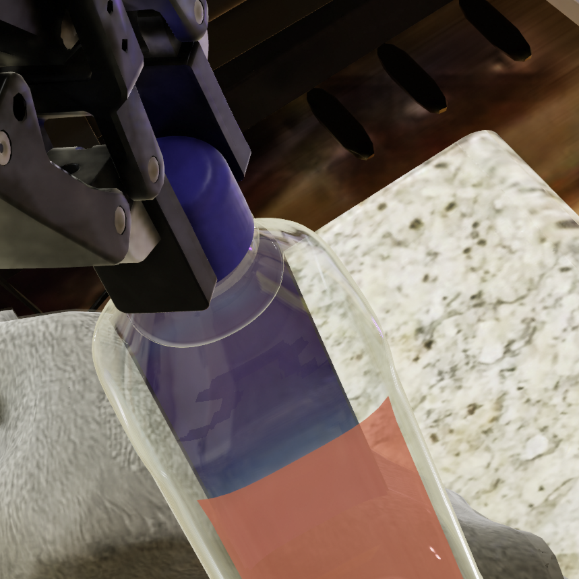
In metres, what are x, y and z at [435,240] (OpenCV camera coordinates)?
(0.065, -0.021, 1.056)

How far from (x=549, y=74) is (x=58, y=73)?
1.945 meters

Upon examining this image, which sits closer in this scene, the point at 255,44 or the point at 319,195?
the point at 255,44

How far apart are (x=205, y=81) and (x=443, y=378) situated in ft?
1.707

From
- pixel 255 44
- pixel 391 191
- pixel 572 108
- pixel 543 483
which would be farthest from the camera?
pixel 572 108

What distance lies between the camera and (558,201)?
1.056 meters

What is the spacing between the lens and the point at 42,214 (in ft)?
1.362

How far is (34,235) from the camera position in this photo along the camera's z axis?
426mm

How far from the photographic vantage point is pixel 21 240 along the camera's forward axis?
43.0 cm

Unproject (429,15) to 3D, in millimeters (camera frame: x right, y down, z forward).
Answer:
(145, -284, 2473)

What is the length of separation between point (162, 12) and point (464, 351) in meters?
0.546

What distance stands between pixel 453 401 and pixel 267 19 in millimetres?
924

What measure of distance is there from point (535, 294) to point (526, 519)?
0.116m

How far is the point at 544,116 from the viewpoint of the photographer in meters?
2.322

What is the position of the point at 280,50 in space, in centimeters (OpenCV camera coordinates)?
(-0.9, -23.7, 237.3)

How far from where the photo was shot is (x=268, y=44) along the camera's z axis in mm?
2385

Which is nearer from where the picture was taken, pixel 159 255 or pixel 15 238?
pixel 15 238

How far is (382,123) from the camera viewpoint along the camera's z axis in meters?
2.390

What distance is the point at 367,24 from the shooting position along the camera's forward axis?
239.4cm

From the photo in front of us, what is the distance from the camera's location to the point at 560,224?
3.412 feet

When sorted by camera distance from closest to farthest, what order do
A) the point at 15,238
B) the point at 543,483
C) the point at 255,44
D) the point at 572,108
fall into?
the point at 15,238 < the point at 543,483 < the point at 255,44 < the point at 572,108

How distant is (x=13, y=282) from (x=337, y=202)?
1.128 feet

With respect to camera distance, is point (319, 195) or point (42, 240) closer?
point (42, 240)
